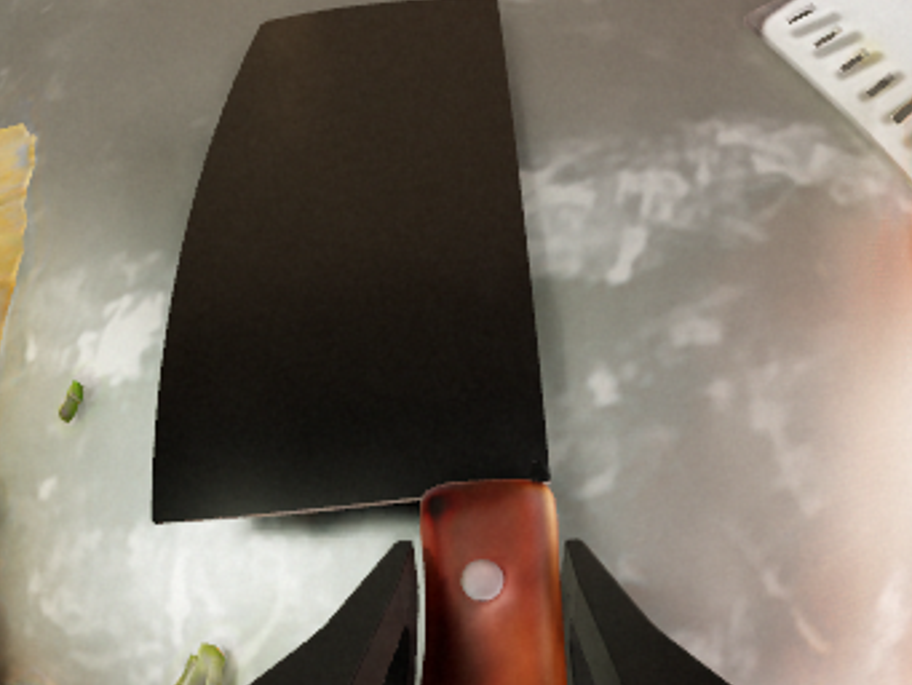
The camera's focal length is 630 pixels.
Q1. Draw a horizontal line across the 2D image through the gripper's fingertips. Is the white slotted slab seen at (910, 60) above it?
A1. yes

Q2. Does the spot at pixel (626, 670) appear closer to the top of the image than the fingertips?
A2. no

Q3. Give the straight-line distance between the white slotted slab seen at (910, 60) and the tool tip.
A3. 24.1 cm

